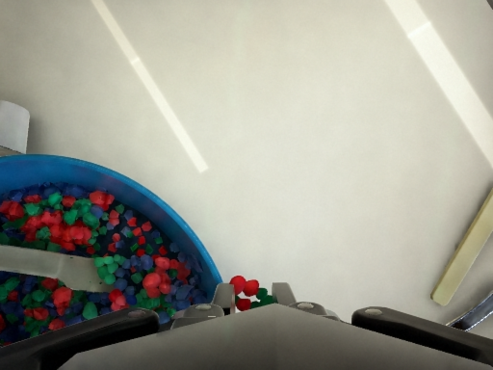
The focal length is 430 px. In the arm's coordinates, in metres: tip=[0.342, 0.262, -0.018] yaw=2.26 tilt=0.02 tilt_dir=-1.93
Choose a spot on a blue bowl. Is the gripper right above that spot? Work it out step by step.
Blue bowl: at (117, 184)
Spot straight below the gripper: (251, 271)
Offset right in the picture ≈ -0.059 m
Offset up in the picture ≈ 0.049 m
Picture right, in the arm's axes = (cos(yaw), sin(yaw)) = (cos(2.26), sin(2.26)) = (-0.636, 0.772)
Picture up, in the arm's axes = (-sin(yaw), cos(yaw)) = (-0.772, -0.636)
Move = offset right · picture right + offset up · picture up = -0.059 · (-0.636, 0.772) + 0.049 · (-0.772, -0.636) = (0.000, -0.077) m
Goal = tip + move = (0.342, 0.262) + (0.000, -0.077) = (0.342, 0.185) m
Length of the move = √(0.000² + (-0.077)²) = 0.077 m
Lined up (within 0.02 m)? 0.077 ≥ 0.02, so no
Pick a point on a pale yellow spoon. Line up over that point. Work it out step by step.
Pale yellow spoon: at (444, 294)
Spot straight below the gripper: (251, 271)
Offset right in the picture ≈ 0.110 m
Offset up in the picture ≈ -0.013 m
Picture right, in the arm's axes = (cos(yaw), sin(yaw)) = (cos(2.26), sin(2.26)) = (-0.636, 0.772)
Picture up, in the arm's axes = (-sin(yaw), cos(yaw)) = (-0.772, -0.636)
Move = offset right · picture right + offset up · picture up = 0.110 · (-0.636, 0.772) + (-0.013) · (-0.772, -0.636) = (-0.060, 0.093) m
Goal = tip + move = (0.342, 0.262) + (-0.060, 0.093) = (0.282, 0.355) m
Length of the move = √((-0.060)² + 0.093²) = 0.111 m
Lined up already (within 0.02 m)? 0.111 ≥ 0.02, so no
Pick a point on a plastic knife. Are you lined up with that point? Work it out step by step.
Plastic knife: at (74, 274)
Spot straight below the gripper: (251, 271)
Offset right in the picture ≈ -0.085 m
Offset up in the picture ≈ 0.007 m
Picture right, in the arm's axes = (cos(yaw), sin(yaw)) = (cos(2.26), sin(2.26)) = (-0.636, 0.772)
Picture up, in the arm's axes = (-sin(yaw), cos(yaw)) = (-0.772, -0.636)
Move = offset right · picture right + offset up · picture up = -0.085 · (-0.636, 0.772) + 0.007 · (-0.772, -0.636) = (0.049, -0.070) m
Goal = tip + move = (0.342, 0.262) + (0.049, -0.070) = (0.391, 0.192) m
Length of the move = √(0.049² + (-0.070)²) = 0.085 m
Lined up (within 0.02 m)? 0.085 ≥ 0.02, so no
